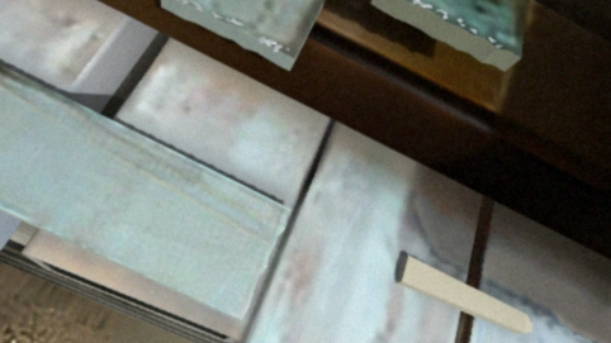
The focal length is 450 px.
Check whether the distance from the camera to the spot at column 31, row 141 is below 21 cm.
(A) Yes
(B) No
(A) Yes
Depth reading at the cream stick at column 507, row 319?
(A) 16.1 cm
(B) 75.4 cm
(C) 34.8 cm
(D) 163.0 cm
(A) 16.1 cm
Let me know whether the blue-grey metal bar at column 28, row 149 is farther from the camera than 30 cm.
(A) Yes
(B) No
(B) No
Report the depth value at the spot at column 508, row 262.
(A) 8.1 cm
(B) 17.6 cm
(B) 17.6 cm
Depth reading at the spot at column 156, row 237?
(A) 3.6 cm
(B) 8.8 cm
(C) 5.6 cm
(D) 13.8 cm
(D) 13.8 cm
Which object has the greater depth, the spot at column 577, row 336 or the spot at column 227, row 295?
(A) the spot at column 577, row 336
(B) the spot at column 227, row 295
(A) the spot at column 577, row 336
From where this photo was taken, how far away is the spot at column 246, row 90?
(A) 17.4 cm
(B) 9.1 cm
(A) 17.4 cm
